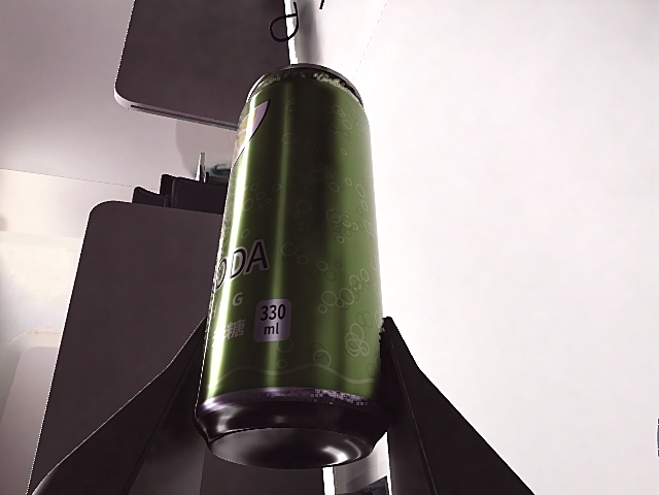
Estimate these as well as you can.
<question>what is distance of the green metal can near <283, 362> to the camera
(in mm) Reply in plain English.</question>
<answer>Along the camera's viewing axis, the green metal can near <283, 362> is 129 millimeters out.</answer>
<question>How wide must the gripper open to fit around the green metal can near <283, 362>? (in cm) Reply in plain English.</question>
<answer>The width of the green metal can near <283, 362> is 5.3 centimeters.</answer>
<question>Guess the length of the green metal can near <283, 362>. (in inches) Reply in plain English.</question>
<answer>End to end, the green metal can near <283, 362> spans about 5.9 inches.</answer>
